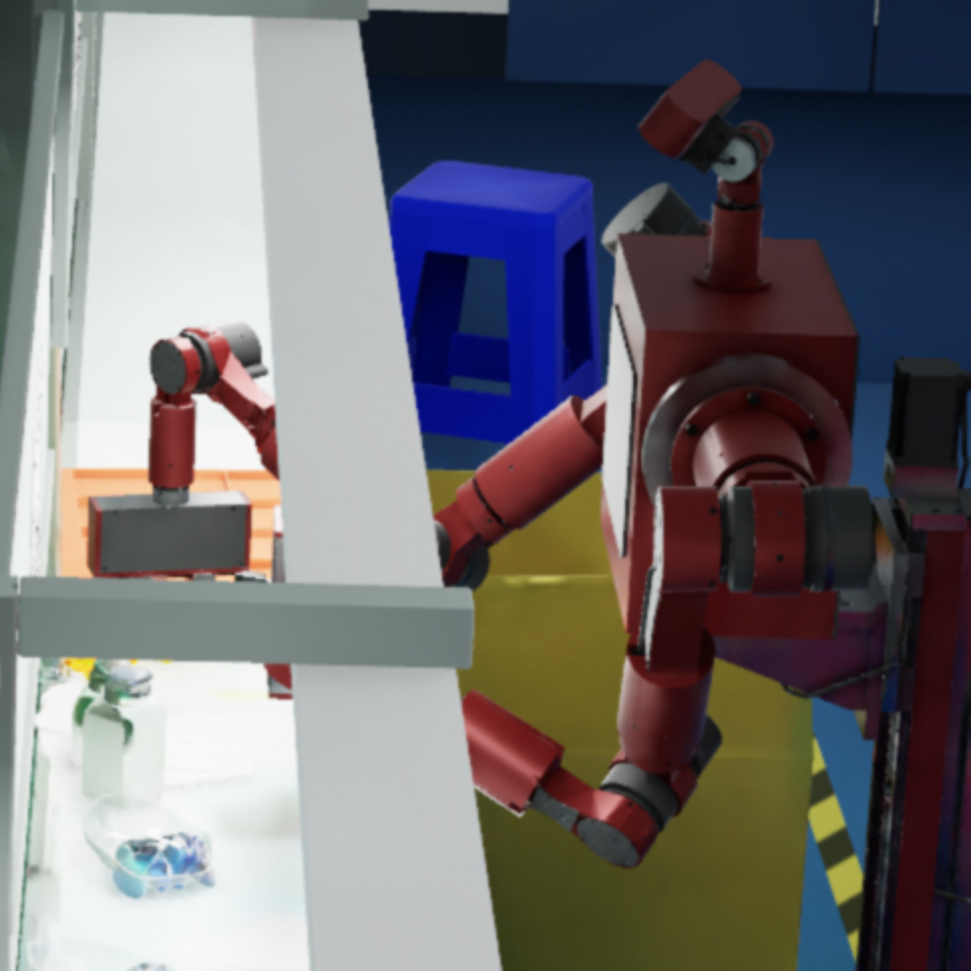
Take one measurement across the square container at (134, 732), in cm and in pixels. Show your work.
Physical size ≈ 7.7 cm
Endpoints: (82, 732), (164, 732)
Apparent size = 164 − 82 = 82 px
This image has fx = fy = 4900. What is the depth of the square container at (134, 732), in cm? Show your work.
Distance from the camera = focal length × physical size ÷ apparent size = 4900 × 7.7 ÷ 82 = 460.1 cm
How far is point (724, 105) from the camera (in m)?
4.183
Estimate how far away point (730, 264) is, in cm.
421.2
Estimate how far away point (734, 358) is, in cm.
406.8
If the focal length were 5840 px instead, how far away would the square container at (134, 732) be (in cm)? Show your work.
Distance from the camera = focal length × physical size ÷ apparent size = 5840 × 7.7 ÷ 82 = 548.4 cm
